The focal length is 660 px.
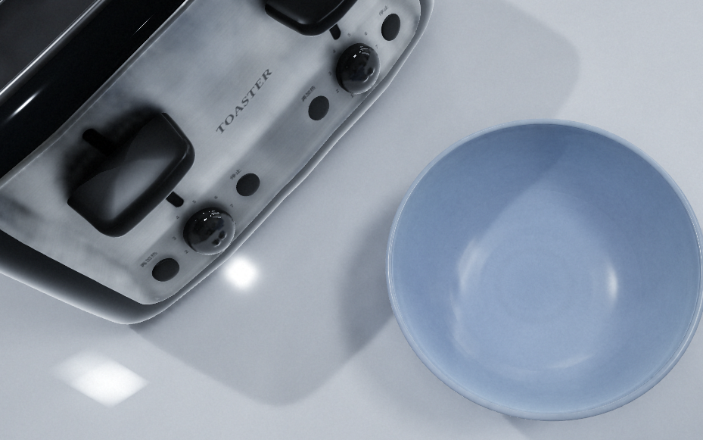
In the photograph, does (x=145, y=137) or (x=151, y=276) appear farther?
(x=151, y=276)

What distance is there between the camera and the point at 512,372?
1.023ft

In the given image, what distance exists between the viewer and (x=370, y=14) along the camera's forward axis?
337 millimetres

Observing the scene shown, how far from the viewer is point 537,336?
1.054 feet

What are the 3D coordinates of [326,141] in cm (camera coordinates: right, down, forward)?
(-1.4, -4.3, 36.1)

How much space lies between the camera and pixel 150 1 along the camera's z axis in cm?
23.2

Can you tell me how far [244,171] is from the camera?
1.087ft

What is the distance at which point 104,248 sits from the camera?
11.76 inches

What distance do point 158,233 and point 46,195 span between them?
69 mm

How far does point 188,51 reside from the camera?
0.259 metres

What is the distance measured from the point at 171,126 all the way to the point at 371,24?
5.05 inches

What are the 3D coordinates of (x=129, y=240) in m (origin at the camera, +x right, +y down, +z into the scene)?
(-0.103, 0.009, 0.307)

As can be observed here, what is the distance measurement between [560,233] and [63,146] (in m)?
0.232

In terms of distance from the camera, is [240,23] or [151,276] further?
[151,276]

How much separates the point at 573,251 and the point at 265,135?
164mm

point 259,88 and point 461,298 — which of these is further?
point 461,298

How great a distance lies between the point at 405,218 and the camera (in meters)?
0.309
